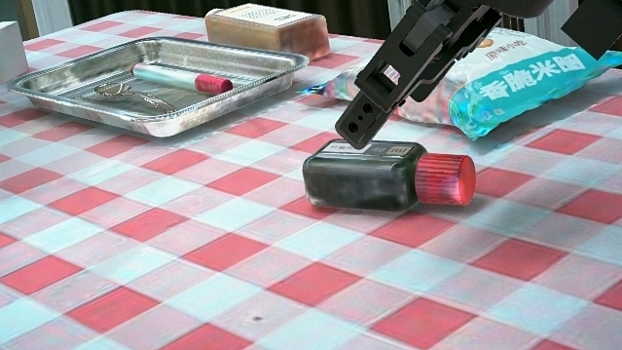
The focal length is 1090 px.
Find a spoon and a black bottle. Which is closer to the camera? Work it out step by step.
Spoon: at (117, 88), depth ≈ 102.2 cm
Black bottle: at (345, 184), depth ≈ 68.5 cm
Compare the depths: 68.5 < 102.2
Closer to the camera: black bottle
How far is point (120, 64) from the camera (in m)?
1.090
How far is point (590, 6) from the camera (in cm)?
54.2
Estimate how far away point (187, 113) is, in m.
0.862
